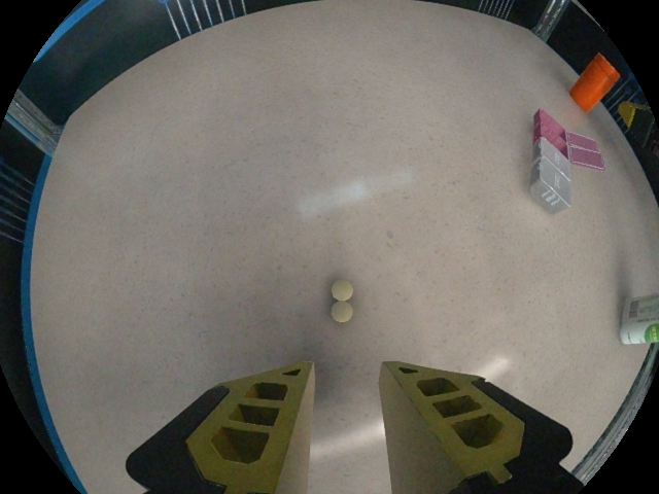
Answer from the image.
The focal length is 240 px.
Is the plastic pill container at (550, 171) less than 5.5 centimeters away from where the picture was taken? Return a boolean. False
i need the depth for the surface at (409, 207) 13.8 centimeters.
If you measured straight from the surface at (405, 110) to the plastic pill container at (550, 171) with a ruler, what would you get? 12.5 centimeters.
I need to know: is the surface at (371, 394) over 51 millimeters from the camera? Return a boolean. True
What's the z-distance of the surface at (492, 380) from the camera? 10.8 centimeters.
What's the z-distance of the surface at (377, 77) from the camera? 17.4 centimeters.
